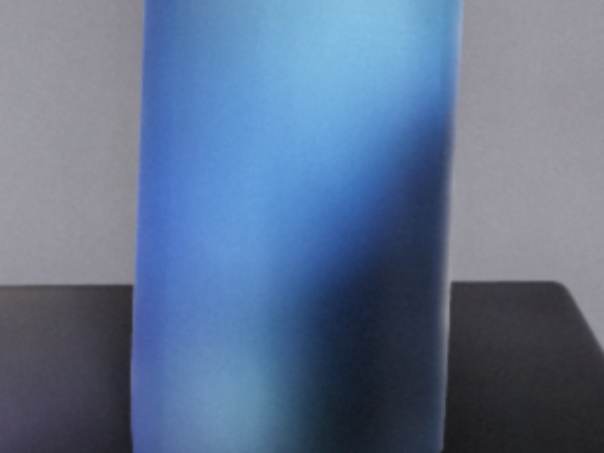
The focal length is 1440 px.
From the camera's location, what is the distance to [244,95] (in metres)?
0.07

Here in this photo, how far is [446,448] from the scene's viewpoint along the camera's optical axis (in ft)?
0.28

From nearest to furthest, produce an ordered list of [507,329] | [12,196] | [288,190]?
1. [288,190]
2. [507,329]
3. [12,196]

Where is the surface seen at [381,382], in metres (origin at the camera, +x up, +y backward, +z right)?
(-0.008, -0.078, 0.004)

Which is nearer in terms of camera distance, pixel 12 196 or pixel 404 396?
pixel 404 396

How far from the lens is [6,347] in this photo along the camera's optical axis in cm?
9.5

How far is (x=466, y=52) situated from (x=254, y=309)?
8.2cm

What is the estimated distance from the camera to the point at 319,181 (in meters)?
0.07

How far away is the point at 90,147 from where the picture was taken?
0.512 ft

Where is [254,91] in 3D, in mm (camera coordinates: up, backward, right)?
(7, -71, -2)

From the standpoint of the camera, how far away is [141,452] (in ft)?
0.27

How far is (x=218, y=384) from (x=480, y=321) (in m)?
0.03

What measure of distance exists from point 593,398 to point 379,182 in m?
0.03

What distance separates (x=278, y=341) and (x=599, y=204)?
0.297ft

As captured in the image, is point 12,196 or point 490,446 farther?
point 12,196

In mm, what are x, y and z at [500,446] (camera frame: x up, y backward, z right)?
(-13, -85, 12)

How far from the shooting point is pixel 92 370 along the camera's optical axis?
0.302 feet

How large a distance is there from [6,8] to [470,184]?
0.174 ft

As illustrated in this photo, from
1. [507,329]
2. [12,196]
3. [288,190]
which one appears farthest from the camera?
[12,196]

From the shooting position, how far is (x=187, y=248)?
0.07 meters

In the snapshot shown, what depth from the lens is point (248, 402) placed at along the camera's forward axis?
0.254 feet
